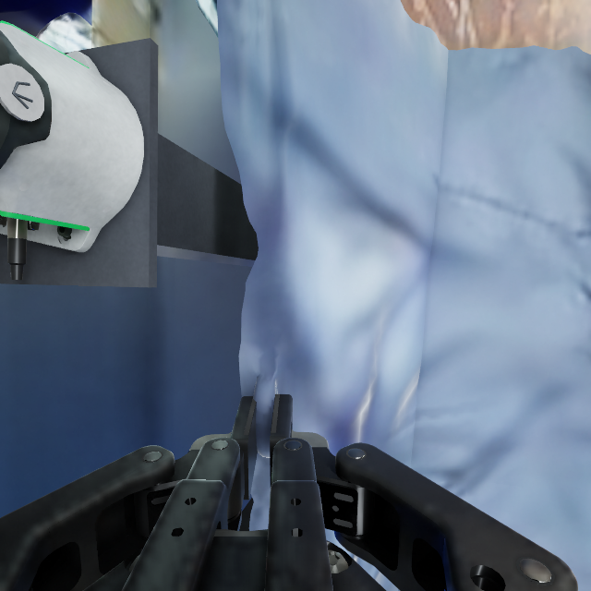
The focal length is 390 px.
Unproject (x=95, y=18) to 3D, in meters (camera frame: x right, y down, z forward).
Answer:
(-0.546, -0.755, 1.052)

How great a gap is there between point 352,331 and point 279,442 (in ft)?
0.326

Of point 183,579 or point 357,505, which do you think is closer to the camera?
point 183,579

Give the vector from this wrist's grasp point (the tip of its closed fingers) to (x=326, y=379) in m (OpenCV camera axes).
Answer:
(0.028, -0.009, 0.033)

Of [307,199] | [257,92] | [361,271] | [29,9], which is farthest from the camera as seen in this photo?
[29,9]

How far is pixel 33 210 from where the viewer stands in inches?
12.06

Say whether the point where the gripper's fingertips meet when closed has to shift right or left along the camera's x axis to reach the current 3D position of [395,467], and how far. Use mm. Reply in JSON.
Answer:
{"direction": "right", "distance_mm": 39}

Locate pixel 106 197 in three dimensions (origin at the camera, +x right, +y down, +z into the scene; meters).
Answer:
(-0.168, -0.088, 0.343)

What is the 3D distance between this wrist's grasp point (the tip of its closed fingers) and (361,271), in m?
0.094

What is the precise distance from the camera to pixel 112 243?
367 mm

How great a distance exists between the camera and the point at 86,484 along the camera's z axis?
9.8 centimetres

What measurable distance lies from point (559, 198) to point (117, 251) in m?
0.359

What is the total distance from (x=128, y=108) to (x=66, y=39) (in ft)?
3.543

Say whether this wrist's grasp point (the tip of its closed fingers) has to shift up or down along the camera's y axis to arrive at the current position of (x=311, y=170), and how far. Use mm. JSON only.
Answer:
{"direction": "up", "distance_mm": 111}

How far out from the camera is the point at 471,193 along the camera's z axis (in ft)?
0.832

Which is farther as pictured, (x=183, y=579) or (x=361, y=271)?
(x=361, y=271)

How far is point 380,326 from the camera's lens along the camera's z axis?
0.739 ft

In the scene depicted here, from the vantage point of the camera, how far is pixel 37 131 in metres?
0.268

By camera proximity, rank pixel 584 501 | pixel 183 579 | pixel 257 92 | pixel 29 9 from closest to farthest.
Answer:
1. pixel 183 579
2. pixel 257 92
3. pixel 584 501
4. pixel 29 9

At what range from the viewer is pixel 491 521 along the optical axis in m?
0.085

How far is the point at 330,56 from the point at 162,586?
204mm

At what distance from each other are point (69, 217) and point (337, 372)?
278 millimetres

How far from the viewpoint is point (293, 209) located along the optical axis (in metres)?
0.177

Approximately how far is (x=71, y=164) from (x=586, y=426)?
0.416 meters

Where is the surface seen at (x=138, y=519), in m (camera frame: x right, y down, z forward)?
(-0.044, 0.063, 0.108)

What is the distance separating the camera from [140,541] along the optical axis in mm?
109

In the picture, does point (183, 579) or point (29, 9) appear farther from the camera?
point (29, 9)
